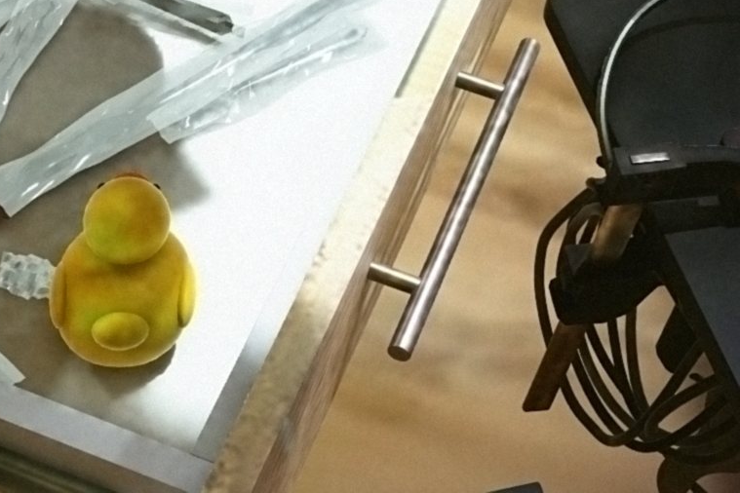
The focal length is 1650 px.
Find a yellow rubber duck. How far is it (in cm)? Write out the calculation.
Position in the image: (150, 280)
Edges: (90, 361), (167, 204)
Size in the image = sqrt((167 - 90)^2 + (361 - 204)^2) = 175 px
Actual size: about 7.7 cm
Distance from the camera = focal length * actual size / size in the image = 1650 * 7.7 / 175 = 72.6 cm
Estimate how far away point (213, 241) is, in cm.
79.4
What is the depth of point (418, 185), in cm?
81.4
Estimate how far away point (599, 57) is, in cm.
86.6
